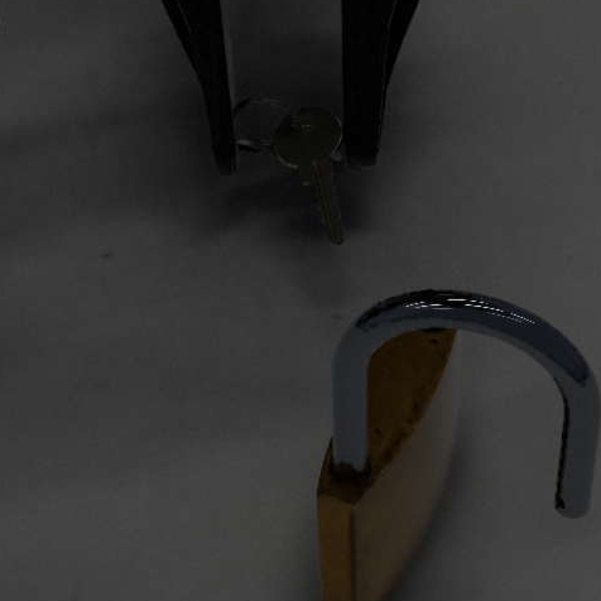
Q: How far from the camera would you say the large brass padlock located at (386, 350) is in inches? Reply in plain English.
A: 16.6 inches.
Q: Could you tell me how far apart the large brass padlock located at (386, 350) and the spot at (107, 226) really are in inches? Reply in plain English.
A: That's roughly 5.3 inches.
Q: How far into the scene is the spot at (581, 254), counting from the camera in inches? Reply in plain English.
A: About 20.1 inches.
Q: For the spot at (253, 215) and the spot at (293, 533), whose distance to the camera is larger? Reply in plain English.
A: That's the spot at (253, 215).
Q: depth of the spot at (83, 179)
Report lengths in inches. Reply in plain English.
A: I'd say 21.2 inches.
